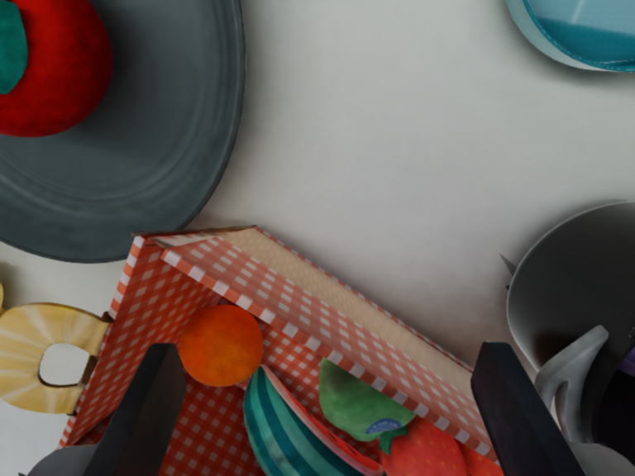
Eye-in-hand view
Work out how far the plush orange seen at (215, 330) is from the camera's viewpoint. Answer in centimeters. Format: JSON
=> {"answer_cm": 23.0}
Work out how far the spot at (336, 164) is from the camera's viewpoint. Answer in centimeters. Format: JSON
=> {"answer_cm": 21.5}
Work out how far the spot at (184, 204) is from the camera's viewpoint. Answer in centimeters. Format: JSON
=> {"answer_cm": 22.4}
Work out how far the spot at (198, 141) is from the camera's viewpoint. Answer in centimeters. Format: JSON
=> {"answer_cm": 21.8}
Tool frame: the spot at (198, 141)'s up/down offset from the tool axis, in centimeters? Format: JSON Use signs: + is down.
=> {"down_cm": -2.5}
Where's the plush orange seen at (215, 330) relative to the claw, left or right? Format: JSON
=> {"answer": "left"}
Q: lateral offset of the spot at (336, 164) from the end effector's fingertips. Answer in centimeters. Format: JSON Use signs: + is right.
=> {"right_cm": 0.8}
